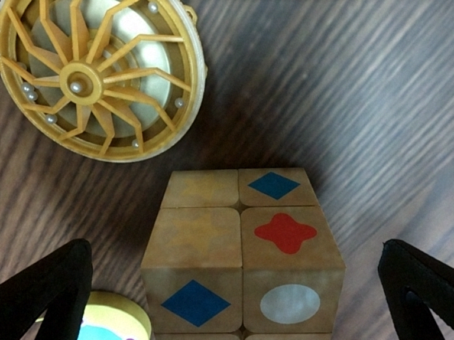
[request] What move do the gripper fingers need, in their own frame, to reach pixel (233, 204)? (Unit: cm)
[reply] left 0.2cm / up 1.6cm / forward 0.5cm
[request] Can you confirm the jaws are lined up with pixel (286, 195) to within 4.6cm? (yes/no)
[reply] yes
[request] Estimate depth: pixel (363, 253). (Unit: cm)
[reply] 13.7cm
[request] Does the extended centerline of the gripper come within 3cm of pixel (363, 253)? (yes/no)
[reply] no
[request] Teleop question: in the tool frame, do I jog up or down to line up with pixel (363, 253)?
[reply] down
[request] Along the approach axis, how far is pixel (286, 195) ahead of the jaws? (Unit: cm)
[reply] 0.9cm
